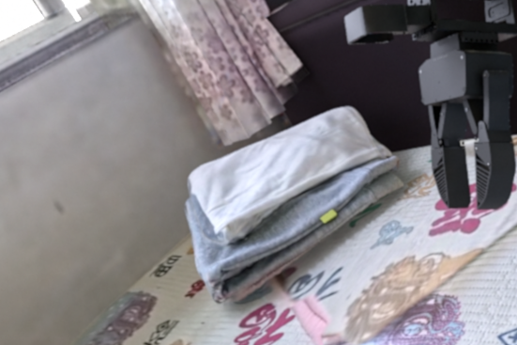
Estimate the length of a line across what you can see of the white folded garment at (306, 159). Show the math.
Actual span ≈ 34.1 cm
Endpoints: (196, 215), (367, 129)
Span in pixels = √((367 - 196)² + (215 - 129)²) = 191 px
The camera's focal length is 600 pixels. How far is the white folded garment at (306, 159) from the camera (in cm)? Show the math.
Distance = focal length × actual span / span in pixels = 600 × 34.1 / 191 = 107.1 cm
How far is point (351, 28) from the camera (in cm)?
58.2
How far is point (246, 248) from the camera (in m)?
0.918
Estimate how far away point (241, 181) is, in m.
1.045
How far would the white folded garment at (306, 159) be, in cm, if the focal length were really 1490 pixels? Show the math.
Distance = focal length × actual span / span in pixels = 1490 × 34.1 / 191 = 266.0 cm
